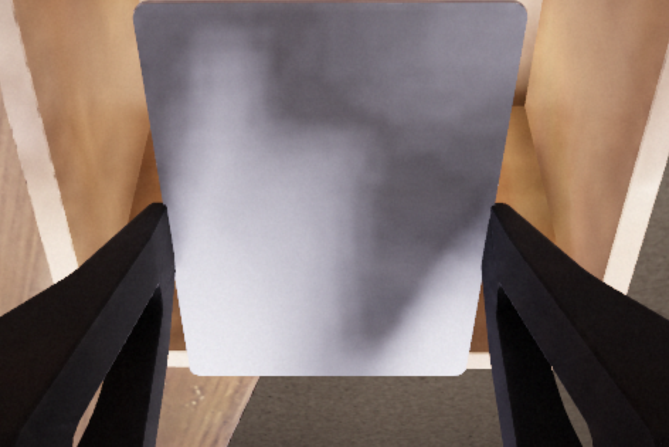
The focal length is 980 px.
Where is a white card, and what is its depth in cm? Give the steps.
Position in the image: (377, 163)
Opposite edges: (160, 188), (497, 188)
Apparent size = 497 − 160 = 337 px
True size ≈ 5.4 cm
Distance = focal length × true size / apparent size = 980 × 5.4 / 337 = 15.7 cm
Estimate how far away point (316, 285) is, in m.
0.174
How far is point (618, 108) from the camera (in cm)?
18.1
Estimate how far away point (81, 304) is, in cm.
12.0
